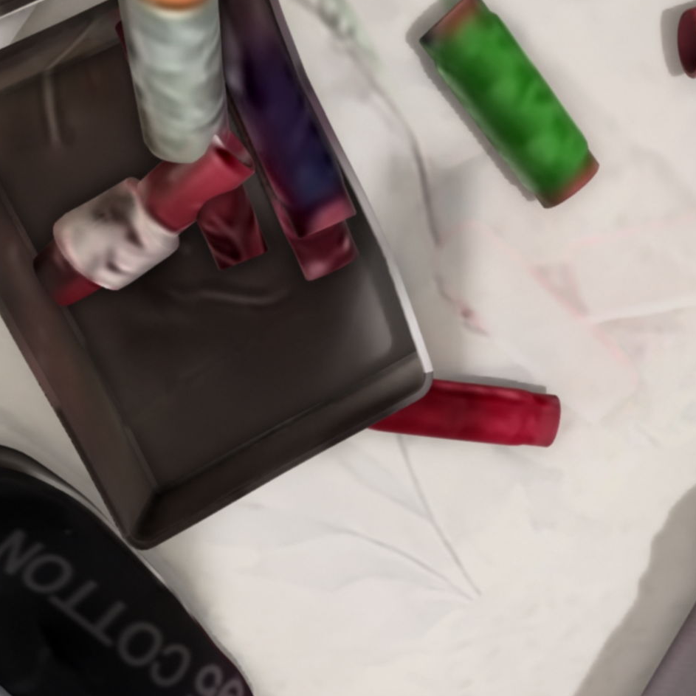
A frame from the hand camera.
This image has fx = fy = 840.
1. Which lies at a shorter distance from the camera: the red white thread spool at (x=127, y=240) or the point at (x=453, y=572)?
red white thread spool at (x=127, y=240)
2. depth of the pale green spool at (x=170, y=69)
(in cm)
15.5
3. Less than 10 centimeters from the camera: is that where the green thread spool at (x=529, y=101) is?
No.
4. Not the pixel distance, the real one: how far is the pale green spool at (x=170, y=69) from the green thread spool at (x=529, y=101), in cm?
7.7
